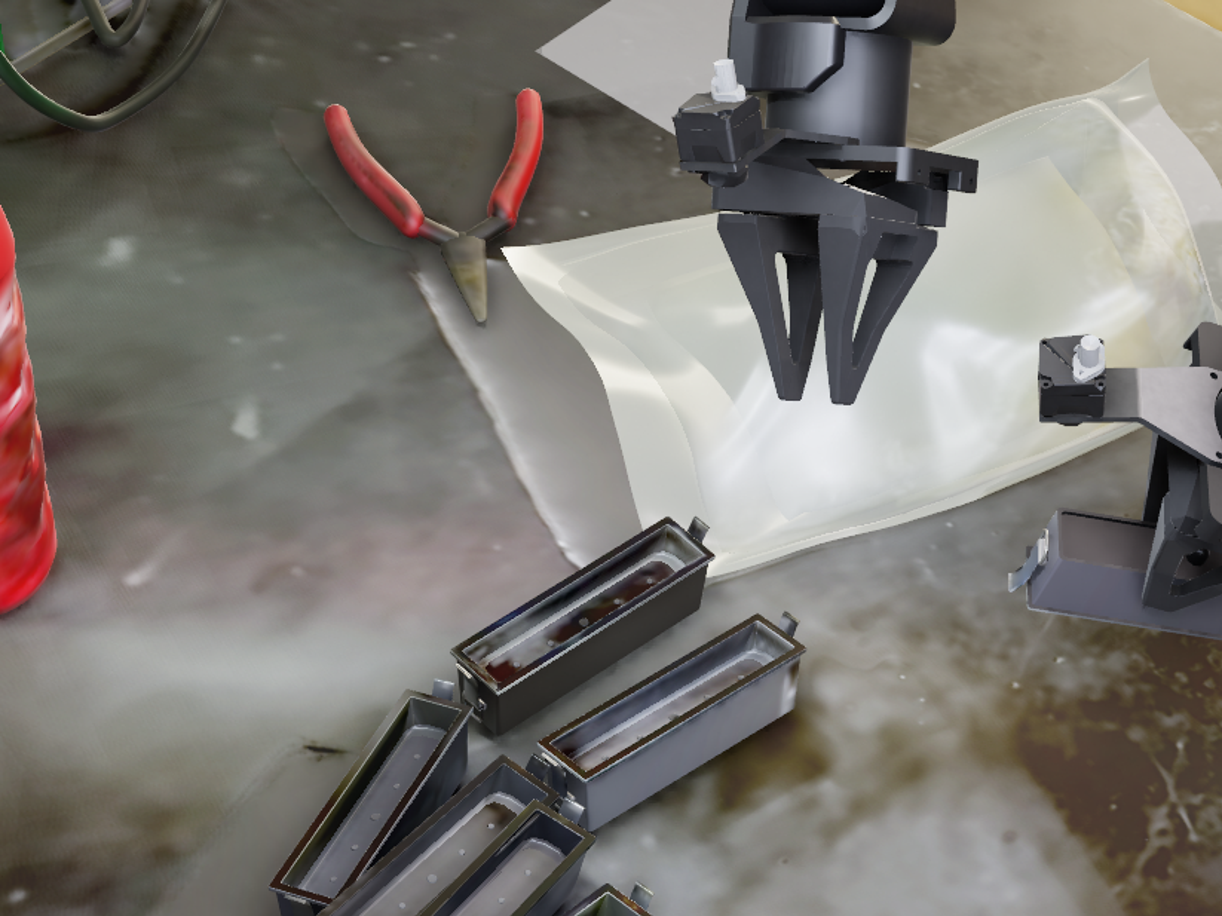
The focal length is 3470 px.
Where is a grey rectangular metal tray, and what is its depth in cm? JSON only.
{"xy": [686, 710], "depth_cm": 149.8}
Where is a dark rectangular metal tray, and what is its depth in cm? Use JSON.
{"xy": [593, 637], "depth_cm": 151.1}
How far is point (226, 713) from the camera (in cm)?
151.8
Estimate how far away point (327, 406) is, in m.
1.650
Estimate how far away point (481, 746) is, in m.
1.513
